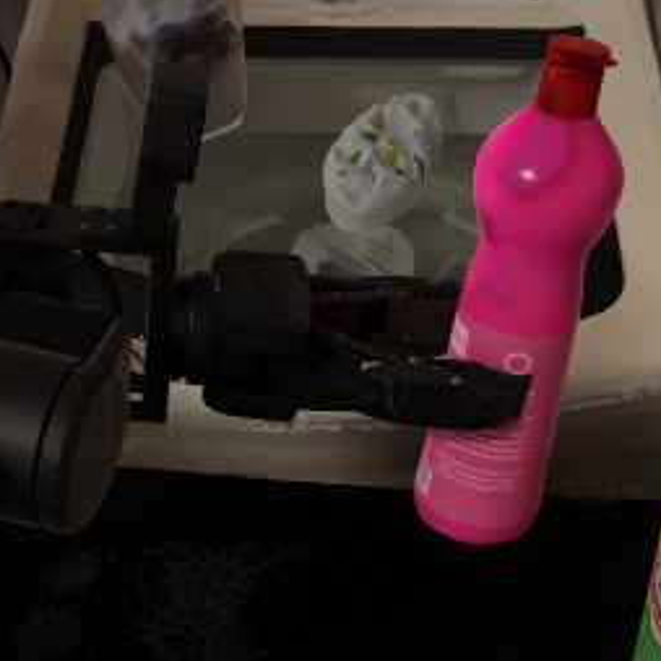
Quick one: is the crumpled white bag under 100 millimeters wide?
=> yes
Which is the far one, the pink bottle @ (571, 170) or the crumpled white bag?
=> the crumpled white bag
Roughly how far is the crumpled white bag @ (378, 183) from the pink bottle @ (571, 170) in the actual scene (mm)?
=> 464 millimeters
